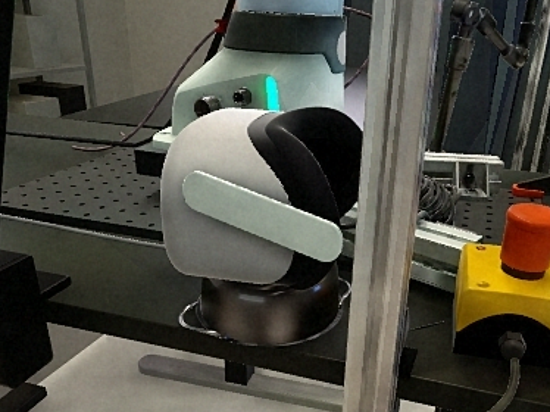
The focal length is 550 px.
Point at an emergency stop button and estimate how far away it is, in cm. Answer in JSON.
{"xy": [519, 277], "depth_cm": 37.1}
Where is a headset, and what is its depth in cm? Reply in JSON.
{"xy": [215, 178], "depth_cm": 30.6}
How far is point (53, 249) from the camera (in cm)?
51.4
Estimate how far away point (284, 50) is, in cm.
52.8
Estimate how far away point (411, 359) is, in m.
0.374
